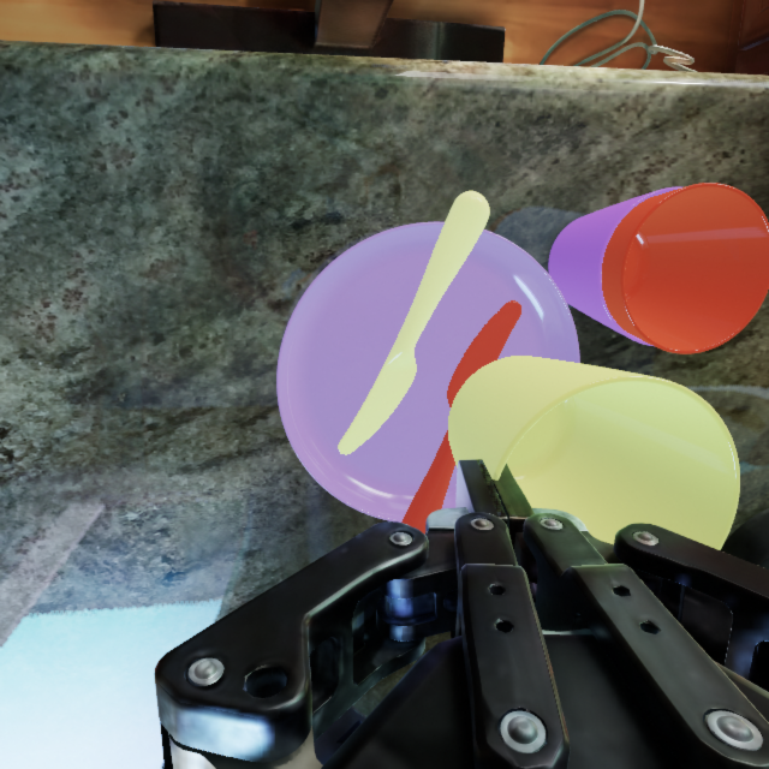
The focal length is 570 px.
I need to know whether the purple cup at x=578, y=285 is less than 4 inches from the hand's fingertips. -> nope
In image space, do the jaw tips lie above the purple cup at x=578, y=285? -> nope
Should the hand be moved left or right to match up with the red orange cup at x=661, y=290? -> right
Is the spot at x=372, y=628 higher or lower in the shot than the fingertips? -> lower
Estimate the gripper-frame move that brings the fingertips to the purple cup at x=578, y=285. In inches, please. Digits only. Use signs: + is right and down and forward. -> [3, -2, 6]
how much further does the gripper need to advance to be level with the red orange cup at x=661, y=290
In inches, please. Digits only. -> 7
